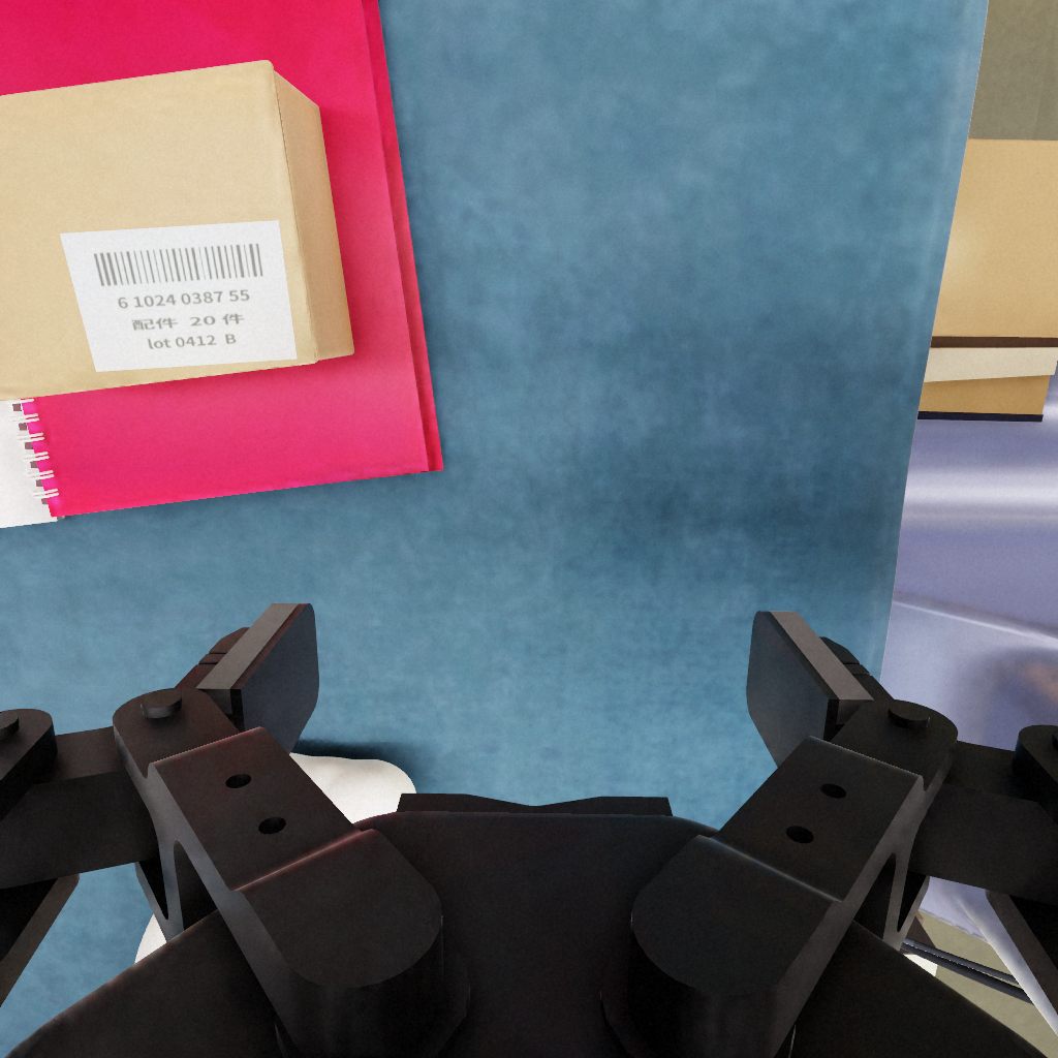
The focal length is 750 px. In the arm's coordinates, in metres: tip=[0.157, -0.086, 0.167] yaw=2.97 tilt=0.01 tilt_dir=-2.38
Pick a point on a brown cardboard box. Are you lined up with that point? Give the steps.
Brown cardboard box: pixel (136, 169)
Where the gripper would land: (531, 467)
Error right in the picture: about -0.123 m
Error up in the picture: about 0.103 m
Picture right, in the arm's axes = (cos(yaw), sin(yaw)) = (cos(2.97), sin(2.97)) = (-0.985, 0.171)
Picture up, in the arm's axes = (-sin(yaw), cos(yaw)) = (-0.171, -0.985)
Move = error right * picture right + error up * picture up = -0.123 * (-0.985, 0.171) + 0.103 * (-0.171, -0.985) = (0.104, -0.122) m
Target = tip + move = (0.157, -0.086) + (0.104, -0.122) = (0.261, -0.208) m
Distance to move = sqrt(0.104^2 + (-0.122)^2) = 0.160 m
Lined up (within 0.02 m)? 0.160 >= 0.02, so no
